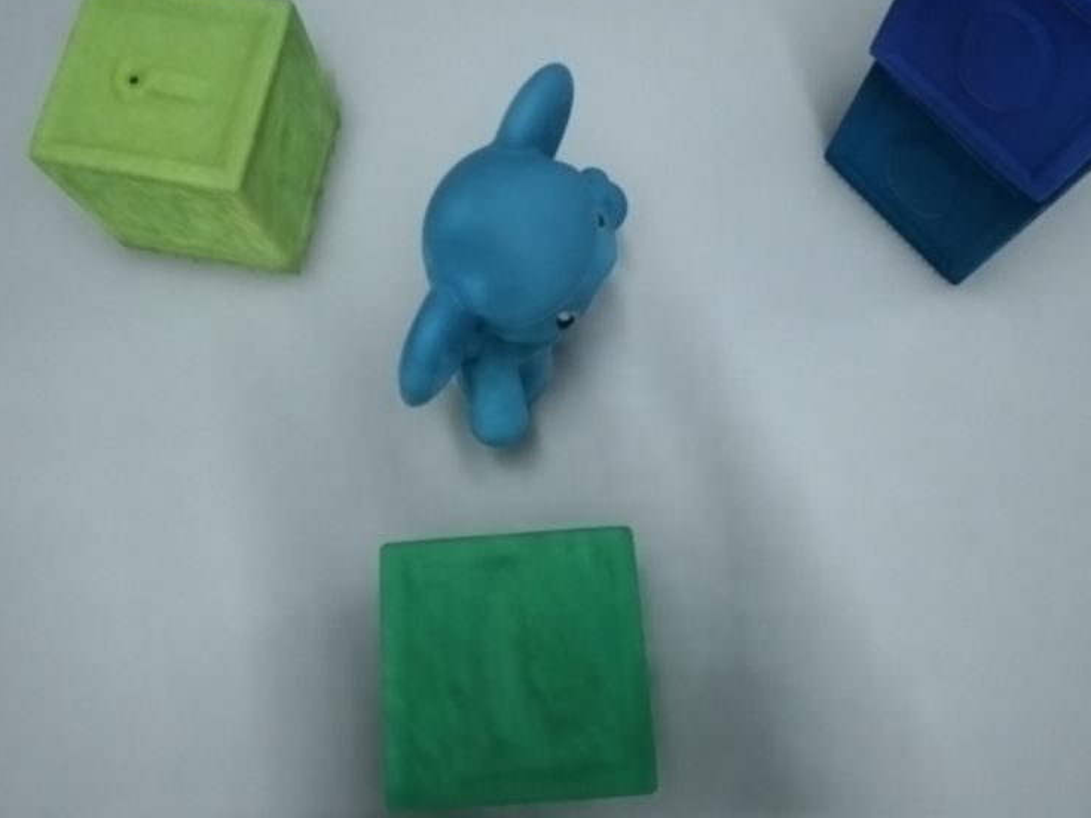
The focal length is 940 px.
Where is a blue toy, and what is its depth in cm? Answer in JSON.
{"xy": [491, 304], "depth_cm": 18.7}
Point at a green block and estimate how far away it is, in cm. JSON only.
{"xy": [562, 637], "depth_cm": 19.4}
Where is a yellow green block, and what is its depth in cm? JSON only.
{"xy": [241, 164], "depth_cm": 22.4}
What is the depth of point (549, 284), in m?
0.187
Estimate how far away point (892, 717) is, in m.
0.239
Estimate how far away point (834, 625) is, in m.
0.245
